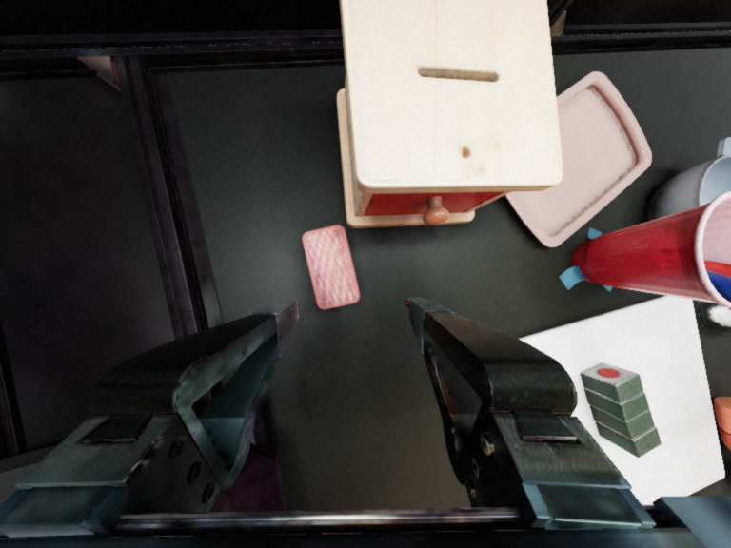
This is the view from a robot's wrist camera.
From the spot at column 194, row 266 to the sushi block @ column 598, row 415 it is 0.492m.
Along the camera's viewing axis, the spot at column 119, row 298 is 0.209m out.
The distance between the lens and the sushi block @ column 598, row 415 is 0.266m.
In this image, the depth of the red cup @ column 697, row 232 is roughly 0.174m.
Depth-wise, the spot at column 194, row 266 exceeds the spot at column 475, row 486 by 0.156m.
The spot at column 410, row 396 appears at a camera distance of 0.249m.
Looking through the camera, the spot at column 586, row 129 is about 0.289m away.
From the viewpoint of this photo, the spot at column 209, row 149 is 0.222m away.
